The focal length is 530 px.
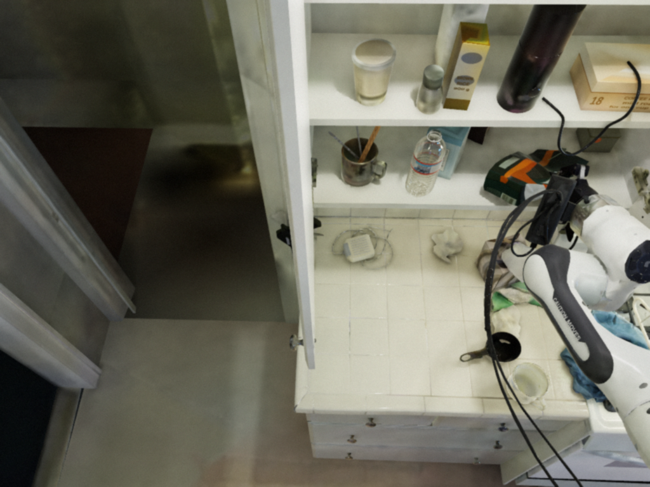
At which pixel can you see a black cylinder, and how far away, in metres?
[553,40], 0.867 metres

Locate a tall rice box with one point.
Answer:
(473,37)

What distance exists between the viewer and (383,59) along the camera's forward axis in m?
0.946

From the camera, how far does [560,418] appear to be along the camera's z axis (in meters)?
1.426

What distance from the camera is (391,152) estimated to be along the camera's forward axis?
4.174 ft

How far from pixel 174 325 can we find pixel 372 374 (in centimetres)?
135.9

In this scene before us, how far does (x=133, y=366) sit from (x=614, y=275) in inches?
83.61

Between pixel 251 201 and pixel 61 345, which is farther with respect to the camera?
pixel 251 201

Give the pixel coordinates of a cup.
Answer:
(368,74)

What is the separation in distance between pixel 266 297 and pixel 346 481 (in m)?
0.910

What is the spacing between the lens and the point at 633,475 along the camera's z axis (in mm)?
1807

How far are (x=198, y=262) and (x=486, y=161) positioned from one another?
5.926 feet

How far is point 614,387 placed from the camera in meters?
0.766

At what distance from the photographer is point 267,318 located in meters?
2.551

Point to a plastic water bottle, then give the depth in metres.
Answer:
[423, 177], 1.125 metres

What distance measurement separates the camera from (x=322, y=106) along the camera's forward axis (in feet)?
3.366

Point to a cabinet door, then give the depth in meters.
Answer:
[285,71], 0.404 meters

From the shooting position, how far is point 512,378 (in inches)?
54.17

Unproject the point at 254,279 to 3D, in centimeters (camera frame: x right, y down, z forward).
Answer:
(-35.3, 17.9, 266.0)

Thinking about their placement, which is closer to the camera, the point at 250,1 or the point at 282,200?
the point at 250,1

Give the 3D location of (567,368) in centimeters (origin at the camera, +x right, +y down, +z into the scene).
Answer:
(67.2, 34.7, 147.5)
